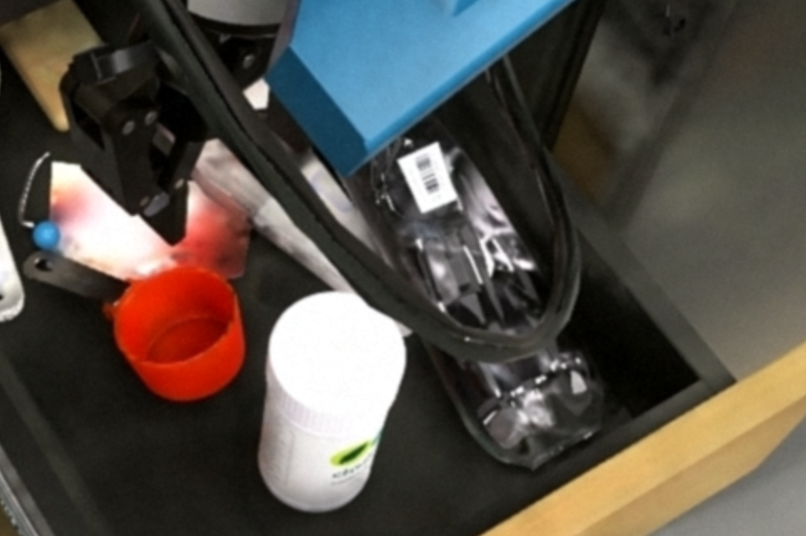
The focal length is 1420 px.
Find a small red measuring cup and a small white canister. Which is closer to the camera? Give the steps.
Small red measuring cup: at (176, 355), depth ≈ 65.2 cm
Small white canister: at (292, 456), depth ≈ 58.3 cm
Comparison: 58.3 < 65.2
Closer: small white canister
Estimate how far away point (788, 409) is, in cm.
57.8
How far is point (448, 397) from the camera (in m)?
0.660
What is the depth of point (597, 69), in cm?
65.5
